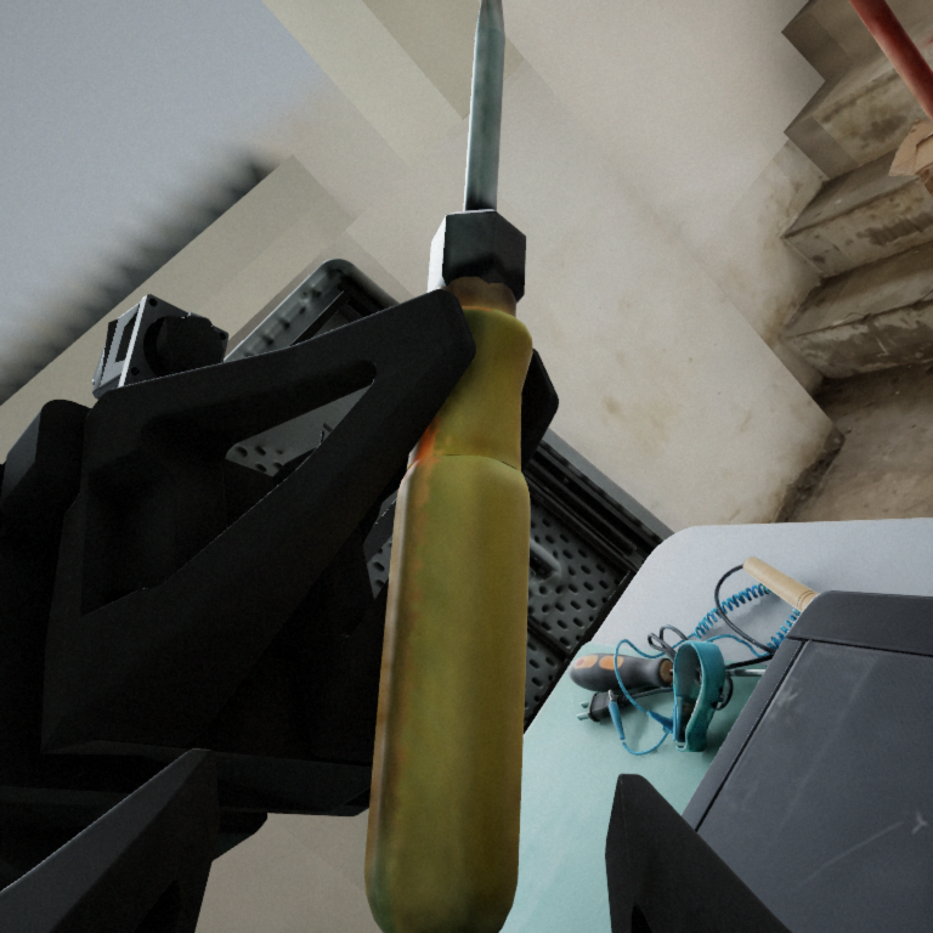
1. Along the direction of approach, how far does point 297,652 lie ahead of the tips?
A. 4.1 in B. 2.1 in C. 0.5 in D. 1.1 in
B
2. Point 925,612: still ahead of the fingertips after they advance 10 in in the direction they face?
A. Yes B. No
B
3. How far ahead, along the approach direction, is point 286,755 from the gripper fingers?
1.3 in
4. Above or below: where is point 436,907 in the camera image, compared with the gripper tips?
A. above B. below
B
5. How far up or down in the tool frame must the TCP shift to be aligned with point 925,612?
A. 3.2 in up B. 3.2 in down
B
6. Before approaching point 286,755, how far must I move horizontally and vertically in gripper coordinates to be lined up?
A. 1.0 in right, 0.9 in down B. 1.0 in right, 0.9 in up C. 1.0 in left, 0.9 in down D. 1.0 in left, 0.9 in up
C
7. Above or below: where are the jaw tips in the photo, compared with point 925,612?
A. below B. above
A
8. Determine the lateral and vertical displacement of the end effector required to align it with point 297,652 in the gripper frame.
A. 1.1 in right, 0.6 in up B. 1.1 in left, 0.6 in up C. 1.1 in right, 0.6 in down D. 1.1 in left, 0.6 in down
D
